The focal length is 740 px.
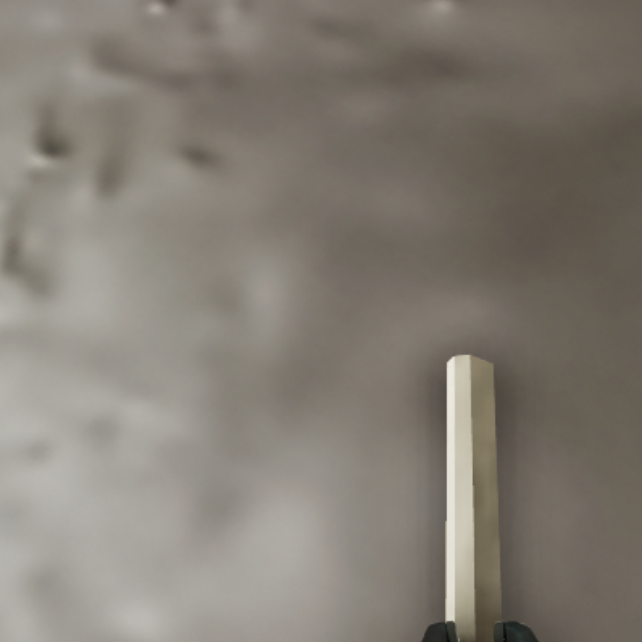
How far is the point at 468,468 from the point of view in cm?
10.5

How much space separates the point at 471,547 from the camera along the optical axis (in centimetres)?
9.8

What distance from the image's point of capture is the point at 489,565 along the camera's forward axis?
0.099 meters

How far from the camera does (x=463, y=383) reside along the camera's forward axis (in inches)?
4.52

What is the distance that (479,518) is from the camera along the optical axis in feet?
0.333

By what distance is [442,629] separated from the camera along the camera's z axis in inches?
3.44

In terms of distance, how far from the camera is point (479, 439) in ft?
0.358
